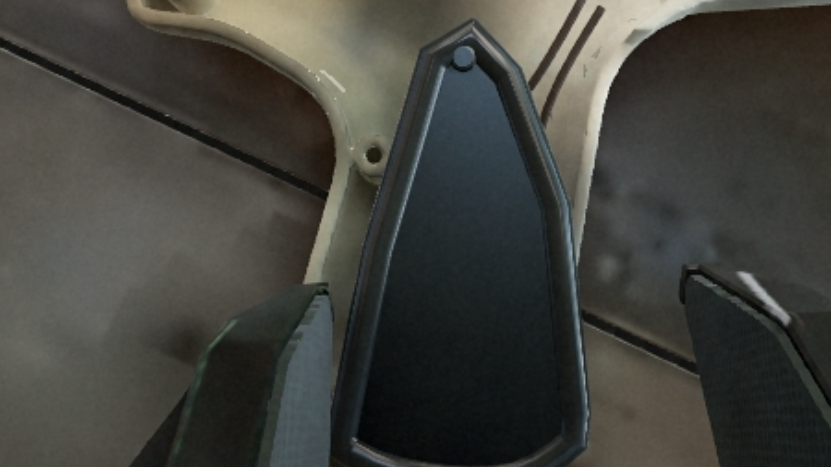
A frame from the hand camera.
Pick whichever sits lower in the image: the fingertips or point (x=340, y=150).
the fingertips
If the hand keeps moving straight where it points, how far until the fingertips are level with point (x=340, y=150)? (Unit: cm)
1.4 centimetres
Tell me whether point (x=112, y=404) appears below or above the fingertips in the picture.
below
